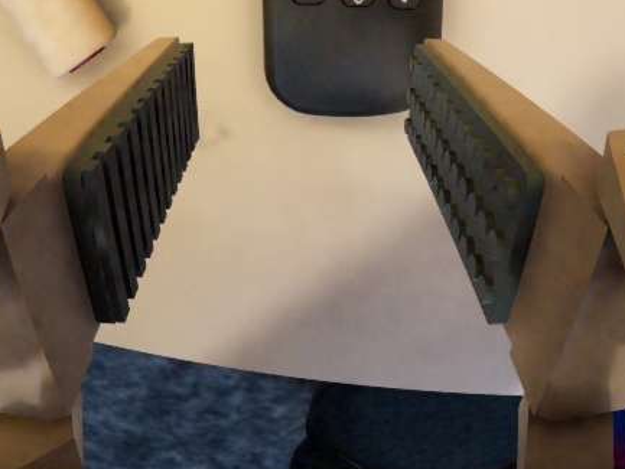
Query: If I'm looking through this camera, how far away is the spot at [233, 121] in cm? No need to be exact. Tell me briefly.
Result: Approximately 18 centimetres.
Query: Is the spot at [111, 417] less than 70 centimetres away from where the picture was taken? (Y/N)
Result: N
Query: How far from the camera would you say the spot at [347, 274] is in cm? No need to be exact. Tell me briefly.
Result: Roughly 22 centimetres from the viewpoint.
